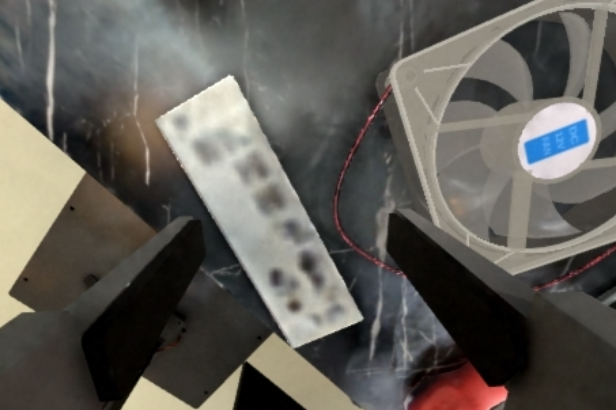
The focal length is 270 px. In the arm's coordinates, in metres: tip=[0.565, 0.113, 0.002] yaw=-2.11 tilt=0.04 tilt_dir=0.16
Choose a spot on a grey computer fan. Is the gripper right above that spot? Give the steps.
Grey computer fan: at (487, 188)
Going straight down, the gripper lands at: (294, 183)
Error right in the image ≈ 0.097 m
Error up in the image ≈ -0.001 m
Image right, in the arm's axes = (cos(yaw), sin(yaw)) = (cos(-2.11), sin(-2.11)) = (-0.513, -0.858)
Image up, in the arm's axes = (-sin(yaw), cos(yaw)) = (0.858, -0.513)
Move = error right × image right + error up × image up = 0.097 × (-0.513, -0.858) + (-0.001) × (0.858, -0.513) = (-0.051, -0.083) m
New position = tip + move = (0.565, 0.113) + (-0.051, -0.083) = (0.514, 0.030) m
Distance to move = √((-0.051)² + (-0.083)²) = 0.097 m
Lined up (within 0.02 m)? 0.097 ≥ 0.02, so no
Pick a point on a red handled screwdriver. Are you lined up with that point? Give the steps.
Red handled screwdriver: at (460, 401)
Going straight down, the gripper lands at: (294, 183)
Error right in the image ≈ 0.098 m
Error up in the image ≈ -0.134 m
Image right, in the arm's axes = (cos(yaw), sin(yaw)) = (cos(-2.11), sin(-2.11)) = (-0.513, -0.858)
Image up, in the arm's axes = (-sin(yaw), cos(yaw)) = (0.858, -0.513)
Move = error right × image right + error up × image up = 0.098 × (-0.513, -0.858) + (-0.134) × (0.858, -0.513) = (-0.165, -0.015) m
New position = tip + move = (0.565, 0.113) + (-0.165, -0.015) = (0.400, 0.098) m
Distance to move = √((-0.165)² + (-0.015)²) = 0.166 m
Lined up (within 0.02 m)? 0.166 ≥ 0.02, so no
